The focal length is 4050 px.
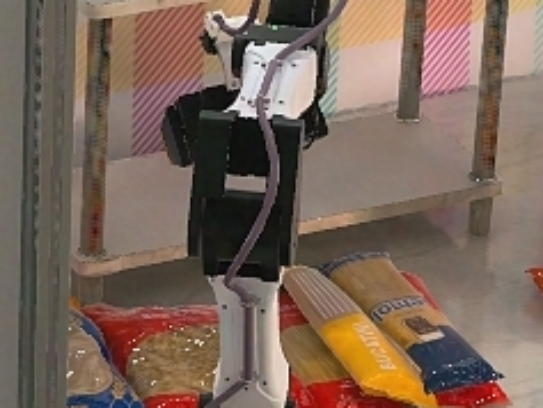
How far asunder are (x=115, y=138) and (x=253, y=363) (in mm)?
913

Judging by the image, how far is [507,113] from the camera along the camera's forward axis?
4.59 metres

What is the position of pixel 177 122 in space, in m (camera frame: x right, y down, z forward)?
(-0.089, -0.077, 3.821)

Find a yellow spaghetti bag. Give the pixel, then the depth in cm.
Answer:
(344, 319), 399.7 cm

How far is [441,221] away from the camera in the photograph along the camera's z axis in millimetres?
4334

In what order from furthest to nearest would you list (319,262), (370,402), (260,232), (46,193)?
1. (319,262)
2. (370,402)
3. (260,232)
4. (46,193)

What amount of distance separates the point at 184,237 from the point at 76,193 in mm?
145

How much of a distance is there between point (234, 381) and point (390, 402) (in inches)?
14.25

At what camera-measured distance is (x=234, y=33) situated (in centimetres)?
378.6

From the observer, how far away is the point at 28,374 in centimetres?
318.4

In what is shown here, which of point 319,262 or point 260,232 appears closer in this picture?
point 260,232

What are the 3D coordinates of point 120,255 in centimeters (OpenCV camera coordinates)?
(-15.2, 5.2, 408.0)

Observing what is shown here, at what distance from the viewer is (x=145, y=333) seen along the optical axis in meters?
3.97

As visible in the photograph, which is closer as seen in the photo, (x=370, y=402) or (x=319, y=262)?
(x=370, y=402)

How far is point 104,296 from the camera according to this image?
4.14 meters

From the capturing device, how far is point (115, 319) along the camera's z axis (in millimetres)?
3993

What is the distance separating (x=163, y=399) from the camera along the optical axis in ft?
12.74

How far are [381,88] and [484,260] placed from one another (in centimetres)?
40.7
